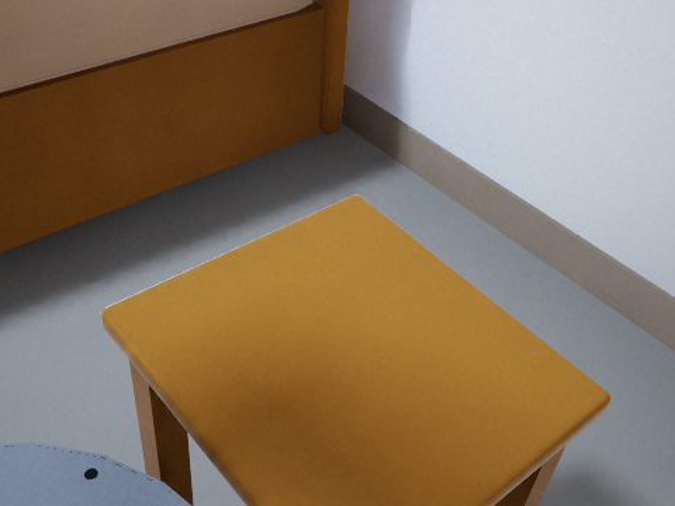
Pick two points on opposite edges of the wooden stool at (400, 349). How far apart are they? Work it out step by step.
True size ≈ 37.5 cm
Opposite edges: (120, 349), (553, 349)
Apparent size = 553 - 120 = 433 px
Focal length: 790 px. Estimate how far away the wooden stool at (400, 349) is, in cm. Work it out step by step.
Distance = focal length · true size / apparent size = 790 · 37.5 / 433 = 68.4 cm
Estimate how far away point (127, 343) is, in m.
0.668
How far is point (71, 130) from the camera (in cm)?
131.1
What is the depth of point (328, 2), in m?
1.489
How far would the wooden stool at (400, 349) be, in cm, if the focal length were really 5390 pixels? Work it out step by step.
Distance = focal length · true size / apparent size = 5390 · 37.5 / 433 = 466.8 cm
